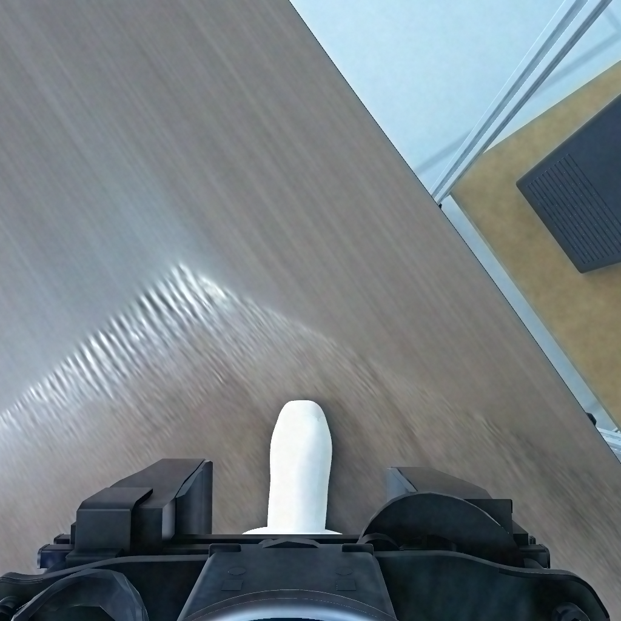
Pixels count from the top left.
What's the range from the camera to the spot at (x=143, y=246)? Answer: Estimated at 225 millimetres.
Could you estimate how far the spot at (x=514, y=162) is from the camera? Answer: Approximately 785 millimetres.
How far does the spot at (x=539, y=238) lie from the point of view of this shot? Answer: I'd say 777 millimetres.
Report the point-to-point distance between the spot at (x=143, y=246) and the spot at (x=71, y=448). Answer: About 86 millimetres.
The spot at (x=544, y=229) — depth? Answer: The spot at (x=544, y=229) sits about 778 millimetres away.
Camera distance of the spot at (x=71, y=448)? Answer: The spot at (x=71, y=448) sits about 219 millimetres away.
Determine the distance from the spot at (x=473, y=285) to the spot at (x=514, y=162). Answer: Roughly 638 millimetres in a straight line.
